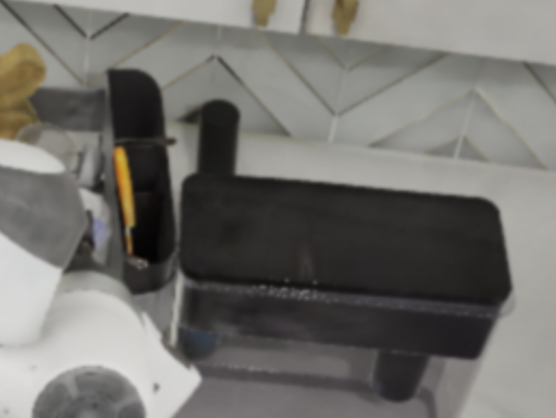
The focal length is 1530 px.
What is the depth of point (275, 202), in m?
1.348
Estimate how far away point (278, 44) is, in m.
1.728
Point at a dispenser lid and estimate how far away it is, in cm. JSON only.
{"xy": [321, 232], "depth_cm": 132.4}
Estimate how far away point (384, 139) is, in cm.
180.1
